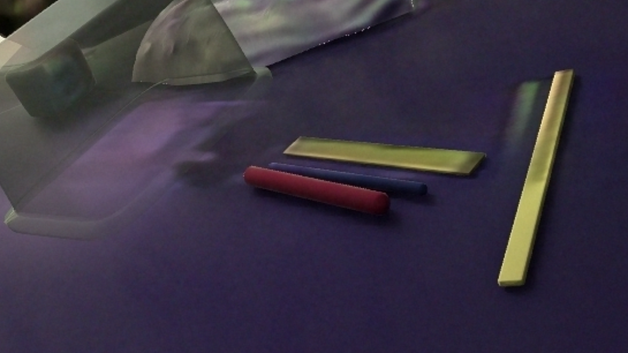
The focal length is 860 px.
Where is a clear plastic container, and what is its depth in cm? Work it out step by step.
Position in the image: (136, 42)
Edges: (1, 185), (215, 7)
Size in pixels = √((215 - 1)² + (185 - 7)²) = 278 px
True size ≈ 22.2 cm
Depth = focal length · true size / size in pixels = 860 · 22.2 / 278 = 68.7 cm
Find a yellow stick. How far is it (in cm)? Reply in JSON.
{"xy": [515, 264], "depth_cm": 40.9}
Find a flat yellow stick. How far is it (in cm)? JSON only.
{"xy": [350, 150], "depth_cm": 57.5}
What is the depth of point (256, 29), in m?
0.769
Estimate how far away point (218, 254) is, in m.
0.541
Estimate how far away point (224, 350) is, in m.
0.456
